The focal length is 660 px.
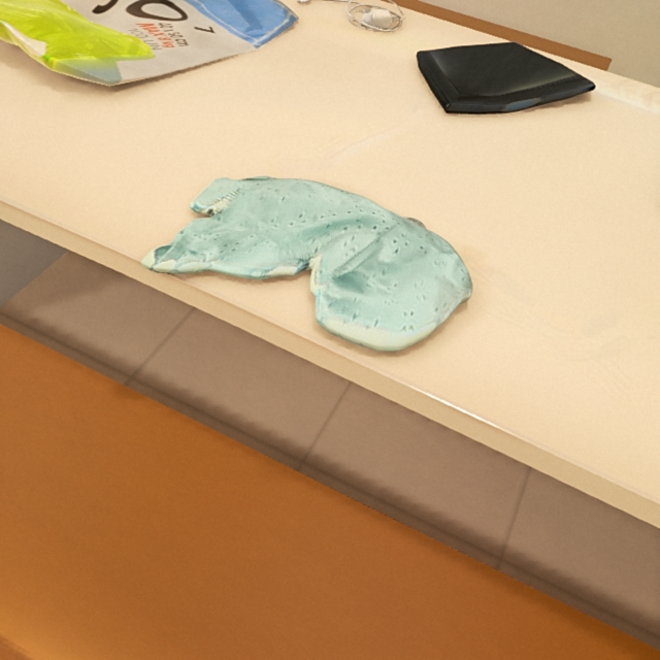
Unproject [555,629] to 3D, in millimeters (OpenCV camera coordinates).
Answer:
(277, 368, 807)

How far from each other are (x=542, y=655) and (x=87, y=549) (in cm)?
56.9

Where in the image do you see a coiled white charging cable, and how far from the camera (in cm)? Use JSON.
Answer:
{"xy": [369, 5], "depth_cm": 138.0}

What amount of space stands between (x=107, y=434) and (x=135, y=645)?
28.9 centimetres

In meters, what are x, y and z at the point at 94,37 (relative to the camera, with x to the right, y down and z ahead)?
(-0.399, -0.495, 1.112)

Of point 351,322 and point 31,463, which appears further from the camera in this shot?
point 31,463

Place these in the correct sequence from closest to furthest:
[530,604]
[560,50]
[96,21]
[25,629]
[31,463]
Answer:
[25,629], [530,604], [31,463], [96,21], [560,50]

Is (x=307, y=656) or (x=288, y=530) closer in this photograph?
(x=307, y=656)

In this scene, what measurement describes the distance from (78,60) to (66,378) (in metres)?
0.51

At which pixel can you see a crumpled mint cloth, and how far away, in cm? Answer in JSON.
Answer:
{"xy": [363, 279], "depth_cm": 81.2}

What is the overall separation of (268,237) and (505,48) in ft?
2.38

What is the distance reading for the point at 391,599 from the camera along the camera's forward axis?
31.96 inches

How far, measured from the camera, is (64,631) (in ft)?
2.47

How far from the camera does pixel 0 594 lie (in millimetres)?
773

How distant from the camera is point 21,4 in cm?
112.5

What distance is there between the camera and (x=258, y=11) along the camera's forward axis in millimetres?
1278

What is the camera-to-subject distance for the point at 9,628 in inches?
29.55

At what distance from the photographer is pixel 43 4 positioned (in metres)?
1.16

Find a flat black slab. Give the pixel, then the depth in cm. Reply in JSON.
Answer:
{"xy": [468, 75], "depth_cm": 119.1}

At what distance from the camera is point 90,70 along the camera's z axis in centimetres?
104.9
